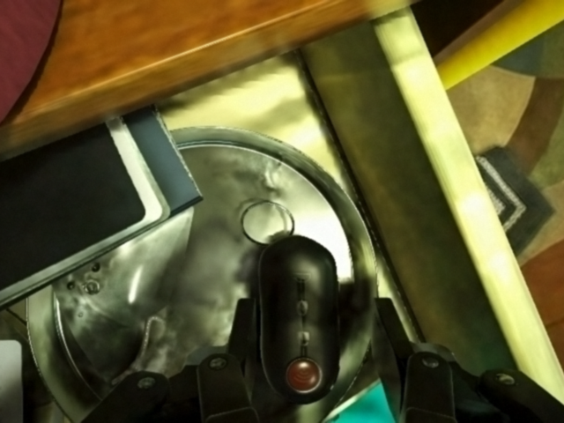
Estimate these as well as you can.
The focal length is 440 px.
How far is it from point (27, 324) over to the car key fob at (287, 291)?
3.6in
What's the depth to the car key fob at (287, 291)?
6.7in
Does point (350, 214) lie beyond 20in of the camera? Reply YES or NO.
NO
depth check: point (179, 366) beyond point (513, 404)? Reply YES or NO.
YES
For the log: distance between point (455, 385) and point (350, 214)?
3.1in
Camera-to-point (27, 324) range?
6.1in
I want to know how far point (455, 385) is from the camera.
4.7in
